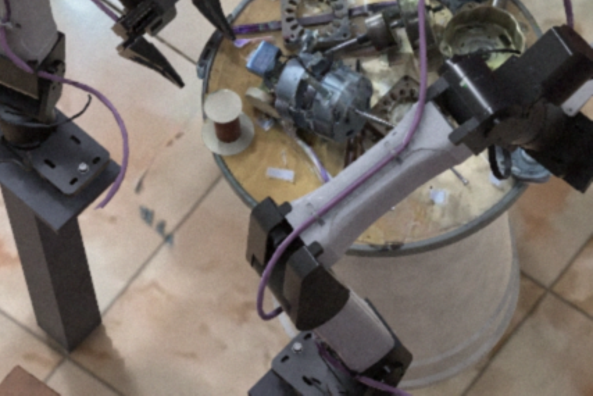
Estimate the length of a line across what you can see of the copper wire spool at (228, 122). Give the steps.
Physical size ~ 5.2 cm
Opposite edges: (204, 122), (251, 122)
Size in the image = 251 - 204 = 47 px
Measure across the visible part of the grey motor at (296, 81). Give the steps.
Physical size ~ 14.4 cm
Opposite edges: (258, 46), (355, 134)
Size in the image = sqrt((355 - 258)**2 + (134 - 46)**2) = 131 px
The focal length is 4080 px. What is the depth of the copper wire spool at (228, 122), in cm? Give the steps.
Depth = focal length * physical size / size in the image = 4080 * 5.2 / 47 = 451.4 cm
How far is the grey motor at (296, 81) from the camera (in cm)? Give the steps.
Depth = focal length * physical size / size in the image = 4080 * 14.4 / 131 = 448.5 cm
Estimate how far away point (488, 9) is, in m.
4.50
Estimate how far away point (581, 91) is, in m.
4.03
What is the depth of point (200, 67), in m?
4.56
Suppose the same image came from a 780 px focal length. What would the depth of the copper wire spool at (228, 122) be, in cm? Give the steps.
Depth = focal length * physical size / size in the image = 780 * 5.2 / 47 = 86.3 cm
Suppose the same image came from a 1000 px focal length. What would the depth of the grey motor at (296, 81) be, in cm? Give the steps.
Depth = focal length * physical size / size in the image = 1000 * 14.4 / 131 = 109.9 cm
